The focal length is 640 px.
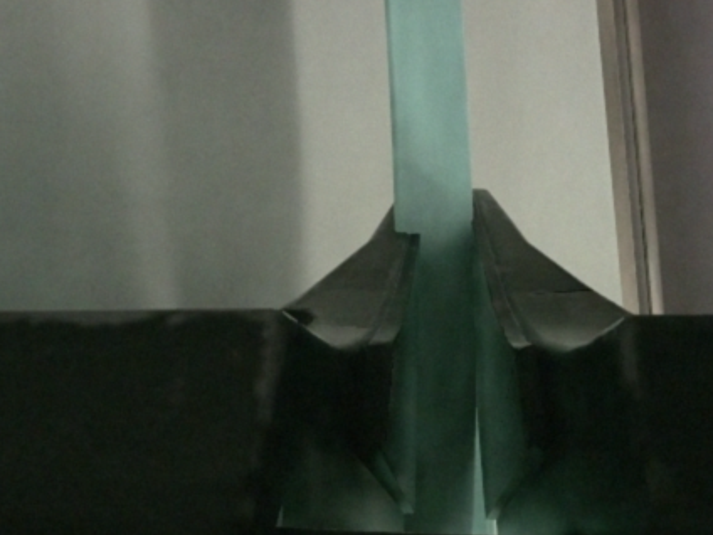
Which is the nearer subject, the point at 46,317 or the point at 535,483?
the point at 46,317

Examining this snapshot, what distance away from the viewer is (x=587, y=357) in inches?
1.59

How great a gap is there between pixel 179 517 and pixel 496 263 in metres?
0.075

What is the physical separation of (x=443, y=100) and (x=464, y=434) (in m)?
0.063

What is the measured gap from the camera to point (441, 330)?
116mm

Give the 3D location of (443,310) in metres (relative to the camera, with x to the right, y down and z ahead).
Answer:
(0.016, 0.008, 0.116)

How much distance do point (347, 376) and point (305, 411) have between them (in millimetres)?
14

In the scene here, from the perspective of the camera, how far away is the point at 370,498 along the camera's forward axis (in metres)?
0.072

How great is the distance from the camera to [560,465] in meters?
0.051

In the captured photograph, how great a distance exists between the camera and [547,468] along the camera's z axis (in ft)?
0.191

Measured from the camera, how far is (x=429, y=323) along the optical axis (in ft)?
0.378

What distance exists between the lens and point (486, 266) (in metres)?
0.098

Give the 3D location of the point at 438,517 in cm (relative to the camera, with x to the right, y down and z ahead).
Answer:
(1.6, 4.9, 12.3)

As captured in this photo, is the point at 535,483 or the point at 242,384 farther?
the point at 535,483

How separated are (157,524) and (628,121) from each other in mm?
418

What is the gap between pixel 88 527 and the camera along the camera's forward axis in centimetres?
3.1

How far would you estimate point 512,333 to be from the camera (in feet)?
0.236

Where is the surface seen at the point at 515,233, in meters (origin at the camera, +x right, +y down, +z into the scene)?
(0.028, -0.006, 0.111)
